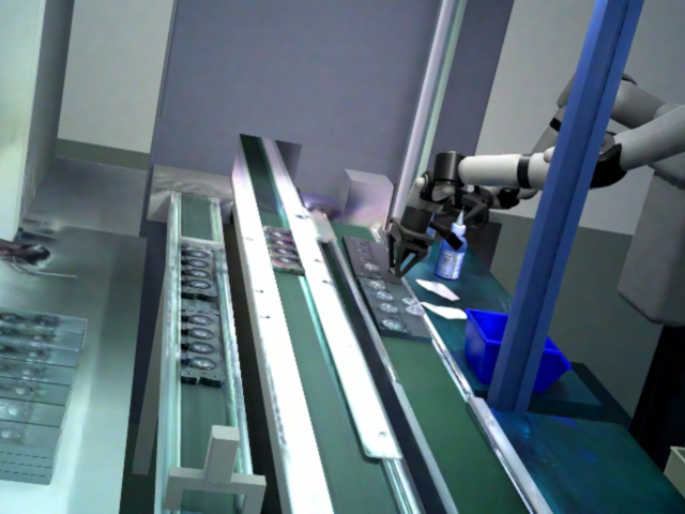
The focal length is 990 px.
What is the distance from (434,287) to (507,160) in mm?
387

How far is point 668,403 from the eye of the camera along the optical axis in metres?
2.058

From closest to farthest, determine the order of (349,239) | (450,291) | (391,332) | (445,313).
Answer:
(391,332), (445,313), (450,291), (349,239)

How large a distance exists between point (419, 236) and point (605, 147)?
0.407 metres

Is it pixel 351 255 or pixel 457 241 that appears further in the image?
pixel 351 255

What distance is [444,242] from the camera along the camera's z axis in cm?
213.6

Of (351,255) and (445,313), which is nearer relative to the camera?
(445,313)

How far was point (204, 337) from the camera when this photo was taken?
1.558 m

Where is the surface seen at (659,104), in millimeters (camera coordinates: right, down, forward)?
(647, -311, 2012)

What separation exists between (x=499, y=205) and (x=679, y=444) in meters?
0.680

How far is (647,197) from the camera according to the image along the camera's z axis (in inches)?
79.00

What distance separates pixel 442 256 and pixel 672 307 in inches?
19.24

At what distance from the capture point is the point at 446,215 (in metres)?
2.354

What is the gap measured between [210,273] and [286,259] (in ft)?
0.699

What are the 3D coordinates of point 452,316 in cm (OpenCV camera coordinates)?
(21.5, 11.6, 193.4)

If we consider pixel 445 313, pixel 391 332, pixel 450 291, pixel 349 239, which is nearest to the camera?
pixel 391 332

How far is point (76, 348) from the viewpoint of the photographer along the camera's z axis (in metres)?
1.752

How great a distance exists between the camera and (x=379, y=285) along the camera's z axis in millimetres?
1949

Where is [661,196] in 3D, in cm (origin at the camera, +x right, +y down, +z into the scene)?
(63.2, -12.0, 195.2)

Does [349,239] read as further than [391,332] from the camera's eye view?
Yes

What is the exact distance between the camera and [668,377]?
2.046 metres

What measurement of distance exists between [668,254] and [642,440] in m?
0.456

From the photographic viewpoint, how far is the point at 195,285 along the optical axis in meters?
1.768
